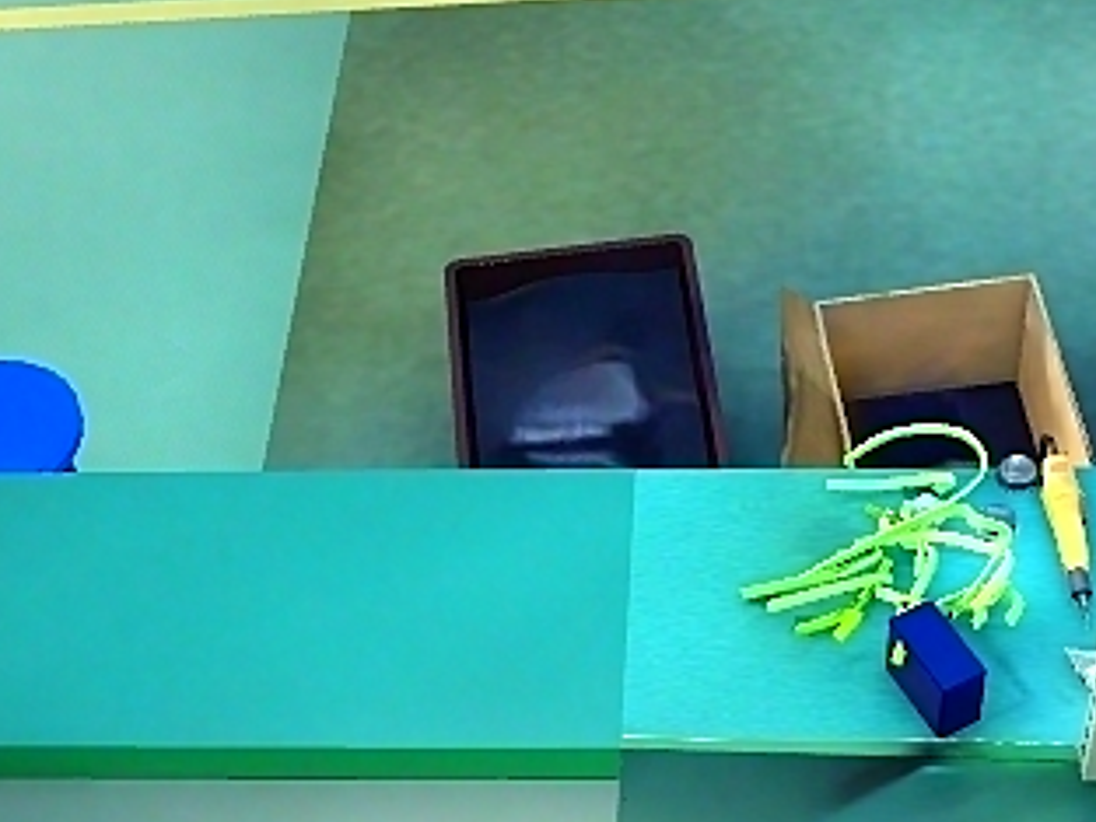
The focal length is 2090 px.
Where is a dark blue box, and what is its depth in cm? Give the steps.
Position in the image: (947, 704)
Edge pixels: (896, 615), (974, 720)
Apparent size = √((974 − 896)² + (720 − 615)²) = 131 px
True size ≈ 15.8 cm
Distance = focal length × true size / apparent size = 2090 × 15.8 / 131 = 252.1 cm
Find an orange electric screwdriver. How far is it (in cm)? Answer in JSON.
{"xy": [1059, 466], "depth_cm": 271.6}
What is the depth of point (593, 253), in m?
3.518
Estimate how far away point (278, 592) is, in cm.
271.5
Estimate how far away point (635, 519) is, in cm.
275.4
